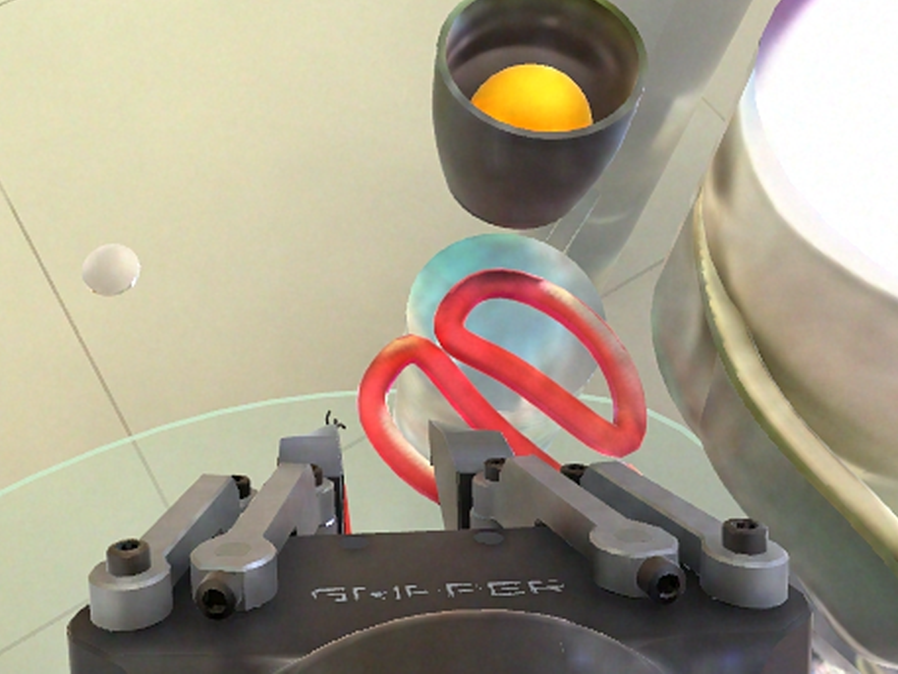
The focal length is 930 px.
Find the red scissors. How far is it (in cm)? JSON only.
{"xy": [405, 462], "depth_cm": 25.7}
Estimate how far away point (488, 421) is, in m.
0.26
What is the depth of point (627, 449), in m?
0.26
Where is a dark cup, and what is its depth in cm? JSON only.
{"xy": [566, 24], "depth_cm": 29.2}
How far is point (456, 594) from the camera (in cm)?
12.0
